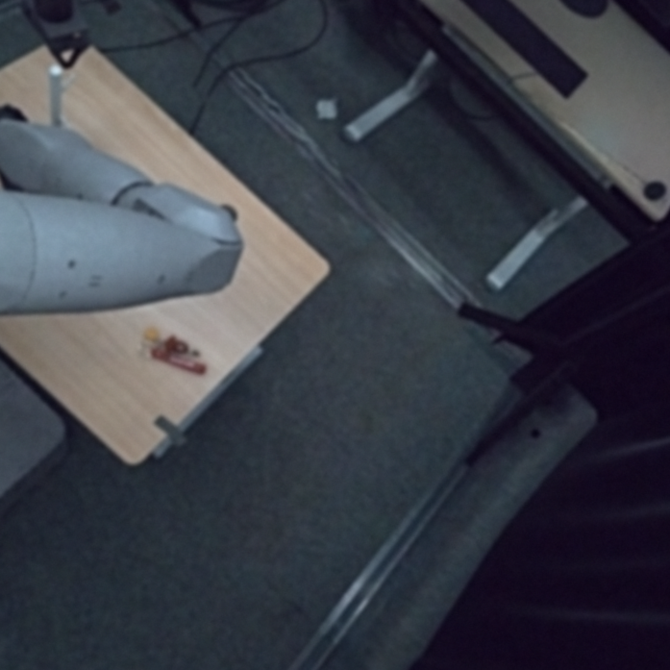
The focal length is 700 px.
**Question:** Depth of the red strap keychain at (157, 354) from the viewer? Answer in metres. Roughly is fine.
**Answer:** Approximately 1.4 m

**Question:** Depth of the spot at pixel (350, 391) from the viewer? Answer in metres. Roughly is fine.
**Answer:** Approximately 2.2 m

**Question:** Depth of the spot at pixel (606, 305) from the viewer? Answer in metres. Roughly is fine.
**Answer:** Approximately 2.0 m

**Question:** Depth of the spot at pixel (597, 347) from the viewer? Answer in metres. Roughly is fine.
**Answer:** Approximately 2.2 m

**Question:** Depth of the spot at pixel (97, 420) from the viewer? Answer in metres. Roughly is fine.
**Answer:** Approximately 1.3 m

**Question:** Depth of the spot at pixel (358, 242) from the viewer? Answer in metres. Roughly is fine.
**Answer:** Approximately 2.4 m

